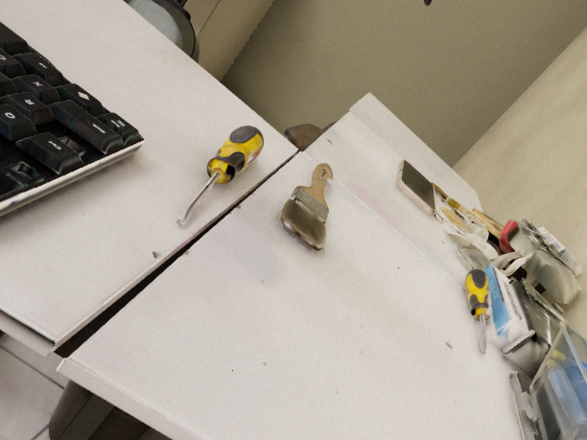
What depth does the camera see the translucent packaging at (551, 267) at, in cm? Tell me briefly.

Maybe 58.3 centimeters.

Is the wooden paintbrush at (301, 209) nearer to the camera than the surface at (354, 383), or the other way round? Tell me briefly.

the surface at (354, 383)

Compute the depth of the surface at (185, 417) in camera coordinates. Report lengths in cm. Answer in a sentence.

The surface at (185, 417) sits about 20.7 centimeters away.

